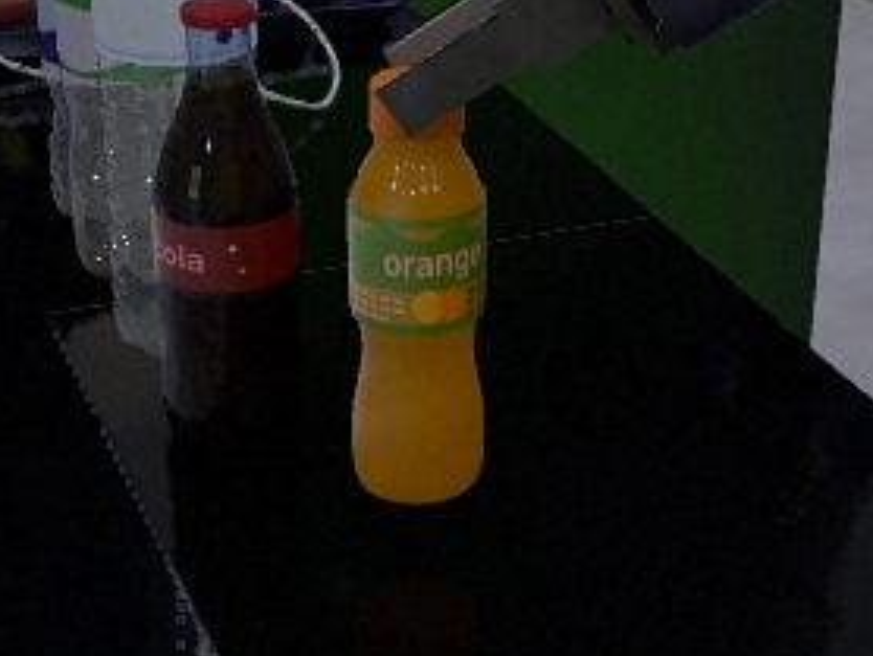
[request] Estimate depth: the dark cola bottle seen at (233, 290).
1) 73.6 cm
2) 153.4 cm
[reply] 1
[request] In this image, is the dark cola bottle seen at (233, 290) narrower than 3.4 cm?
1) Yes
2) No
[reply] 2
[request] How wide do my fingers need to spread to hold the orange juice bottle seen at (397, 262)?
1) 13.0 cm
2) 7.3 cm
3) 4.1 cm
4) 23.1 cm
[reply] 3
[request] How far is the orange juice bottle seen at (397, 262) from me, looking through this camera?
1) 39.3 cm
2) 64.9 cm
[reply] 2
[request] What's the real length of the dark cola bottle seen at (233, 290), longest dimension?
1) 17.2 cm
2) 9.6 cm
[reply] 1
